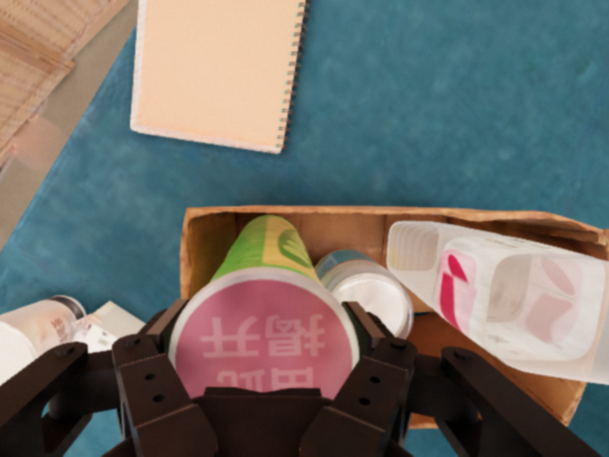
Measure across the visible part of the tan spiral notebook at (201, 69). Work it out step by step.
Physical size ≈ 15.6 cm
Edge pixels: (134, 65), (298, 77)
Apparent size = √((298 − 134)² + (77 − 65)²) = 164 px
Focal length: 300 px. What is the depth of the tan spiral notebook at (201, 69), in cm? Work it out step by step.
Distance from the camera = focal length × physical size ÷ apparent size = 300 × 15.6 ÷ 164 = 28.5 cm
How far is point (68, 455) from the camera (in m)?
0.360
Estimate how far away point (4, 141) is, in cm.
98.5
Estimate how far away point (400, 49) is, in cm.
29.1
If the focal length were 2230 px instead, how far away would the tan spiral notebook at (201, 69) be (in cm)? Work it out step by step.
Distance from the camera = focal length × physical size ÷ apparent size = 2230 × 15.6 ÷ 164 = 212.1 cm
